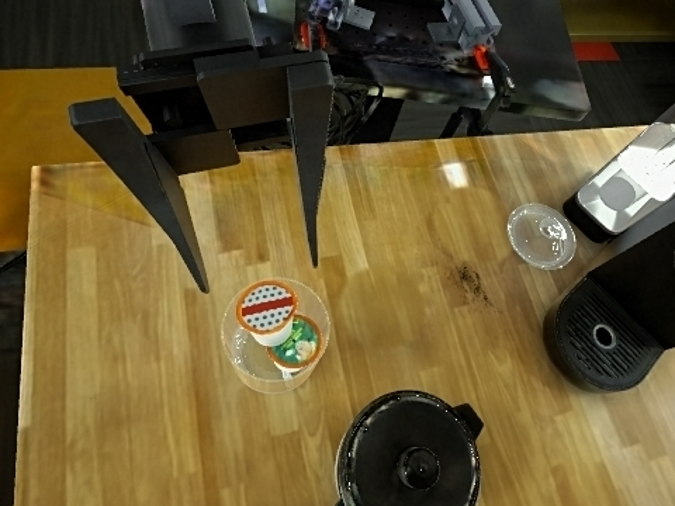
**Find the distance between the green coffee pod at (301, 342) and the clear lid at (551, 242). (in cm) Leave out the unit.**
34.4

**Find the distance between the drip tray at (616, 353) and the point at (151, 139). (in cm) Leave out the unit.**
50.2

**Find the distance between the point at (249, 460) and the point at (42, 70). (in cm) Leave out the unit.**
152.4

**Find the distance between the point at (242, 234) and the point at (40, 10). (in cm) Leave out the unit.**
156.3

